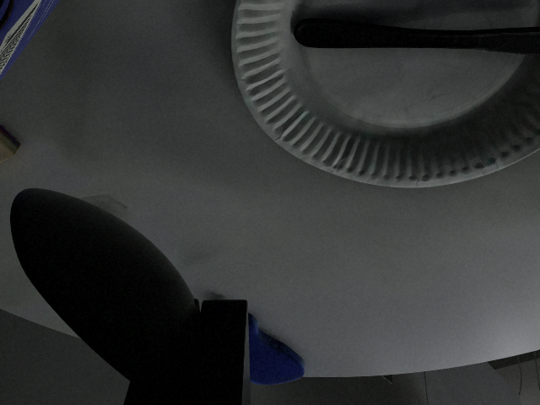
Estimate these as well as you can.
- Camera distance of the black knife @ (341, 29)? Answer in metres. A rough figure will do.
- 0.36 metres
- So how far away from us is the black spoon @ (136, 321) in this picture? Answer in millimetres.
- 66 millimetres
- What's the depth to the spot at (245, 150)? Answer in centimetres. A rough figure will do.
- 44 centimetres
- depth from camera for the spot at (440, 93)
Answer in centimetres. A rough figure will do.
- 39 centimetres
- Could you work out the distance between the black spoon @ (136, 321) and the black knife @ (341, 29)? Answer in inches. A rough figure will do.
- 13 inches
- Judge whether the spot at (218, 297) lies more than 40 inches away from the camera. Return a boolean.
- false
